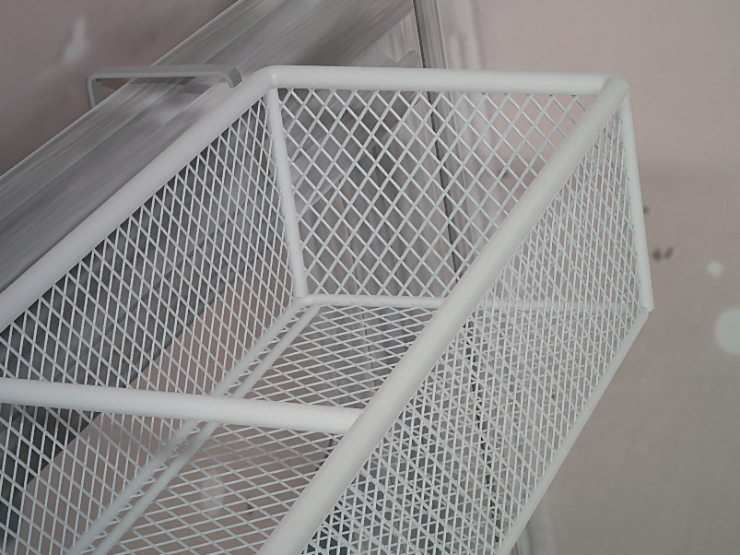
Guess how far the point at (357,467) is from the lens. (in centimetres) Round it. Format: JSON
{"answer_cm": 33}

Pick the farther one: the point at (204,122) or the point at (687,38). Format: JSON
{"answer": "point at (687,38)"}

i need the depth for the point at (729,384)
(in centimetres) Round it. Format: JSON
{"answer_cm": 62}

